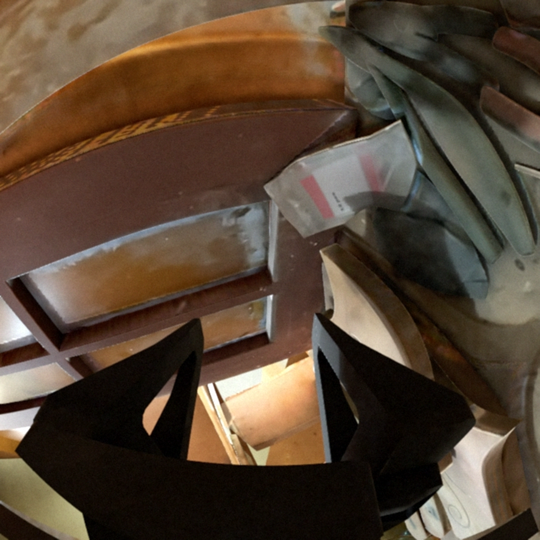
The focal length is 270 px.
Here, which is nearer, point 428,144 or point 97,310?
point 428,144

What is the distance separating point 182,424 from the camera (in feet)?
0.285

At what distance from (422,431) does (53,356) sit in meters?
0.321

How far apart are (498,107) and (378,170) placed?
0.097 m

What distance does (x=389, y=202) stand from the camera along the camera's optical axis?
188 millimetres

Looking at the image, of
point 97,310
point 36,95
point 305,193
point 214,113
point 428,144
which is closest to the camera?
point 36,95

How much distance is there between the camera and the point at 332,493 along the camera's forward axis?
31 mm

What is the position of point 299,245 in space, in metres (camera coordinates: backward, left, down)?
(-0.261, -0.029, -0.023)

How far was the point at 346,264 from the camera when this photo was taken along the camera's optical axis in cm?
18.3

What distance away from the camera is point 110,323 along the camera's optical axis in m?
0.248

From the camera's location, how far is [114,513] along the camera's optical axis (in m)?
0.028

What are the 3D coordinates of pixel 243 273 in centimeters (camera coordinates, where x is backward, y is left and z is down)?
(-28.4, 2.7, 0.3)

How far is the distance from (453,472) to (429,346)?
0.122 meters

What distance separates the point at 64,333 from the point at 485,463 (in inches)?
15.41

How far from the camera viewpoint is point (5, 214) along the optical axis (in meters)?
0.125

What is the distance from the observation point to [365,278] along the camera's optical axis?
170mm

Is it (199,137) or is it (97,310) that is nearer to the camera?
(199,137)
